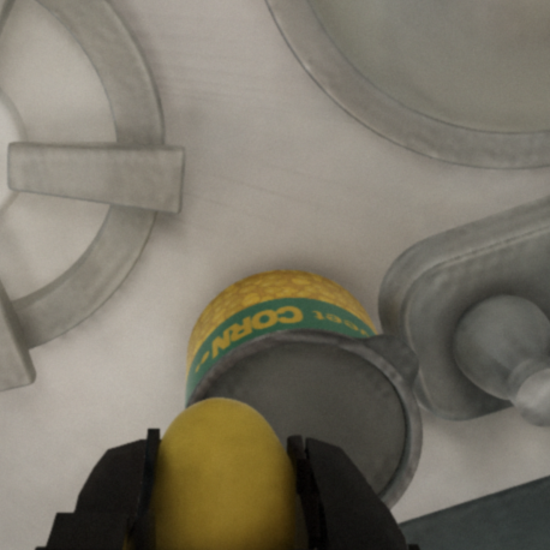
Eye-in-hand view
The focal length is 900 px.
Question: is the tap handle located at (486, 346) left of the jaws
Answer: No

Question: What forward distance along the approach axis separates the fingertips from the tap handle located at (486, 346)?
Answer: About 5.3 centimetres.

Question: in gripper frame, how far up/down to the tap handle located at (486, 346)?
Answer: 1.1 centimetres up.

